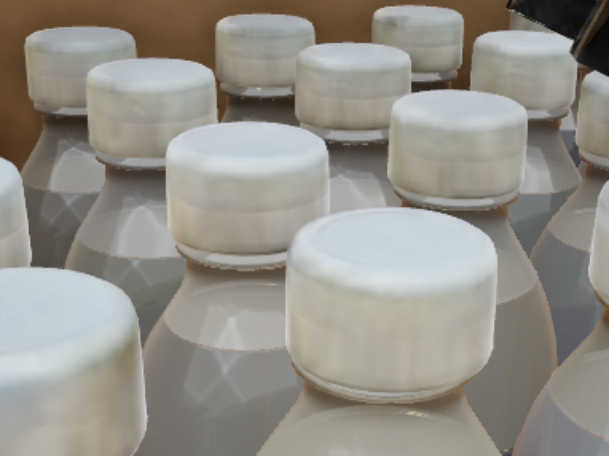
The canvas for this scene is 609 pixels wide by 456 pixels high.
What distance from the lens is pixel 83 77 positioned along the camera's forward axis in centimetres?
30.2

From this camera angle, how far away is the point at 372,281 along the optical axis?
14.2 cm

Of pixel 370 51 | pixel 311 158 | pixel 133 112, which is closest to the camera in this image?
pixel 311 158

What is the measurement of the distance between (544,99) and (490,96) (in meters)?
0.067

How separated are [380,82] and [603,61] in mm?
138

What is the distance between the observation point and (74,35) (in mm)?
310

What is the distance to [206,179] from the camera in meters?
0.192

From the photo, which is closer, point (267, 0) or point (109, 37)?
point (109, 37)

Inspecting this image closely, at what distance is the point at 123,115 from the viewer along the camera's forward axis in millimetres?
253

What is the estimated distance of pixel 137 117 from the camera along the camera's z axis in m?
0.252

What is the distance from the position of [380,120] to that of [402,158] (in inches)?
1.92

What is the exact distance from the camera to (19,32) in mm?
338

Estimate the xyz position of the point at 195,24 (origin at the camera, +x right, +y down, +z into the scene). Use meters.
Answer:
(-0.037, -0.070, 0.363)

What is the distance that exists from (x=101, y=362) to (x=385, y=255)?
0.149 ft

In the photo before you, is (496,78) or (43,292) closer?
(43,292)

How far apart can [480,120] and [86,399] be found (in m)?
0.129

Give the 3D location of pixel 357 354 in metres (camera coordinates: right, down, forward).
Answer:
(0.008, 0.018, 0.146)

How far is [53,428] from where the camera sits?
119 mm

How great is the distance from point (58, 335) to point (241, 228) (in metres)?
0.075

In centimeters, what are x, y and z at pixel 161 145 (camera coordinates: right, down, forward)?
(-3.5, -2.0, 25.5)

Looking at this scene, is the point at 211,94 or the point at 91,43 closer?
the point at 211,94

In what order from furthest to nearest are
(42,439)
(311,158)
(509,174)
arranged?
(509,174) > (311,158) > (42,439)

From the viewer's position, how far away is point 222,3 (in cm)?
36.5
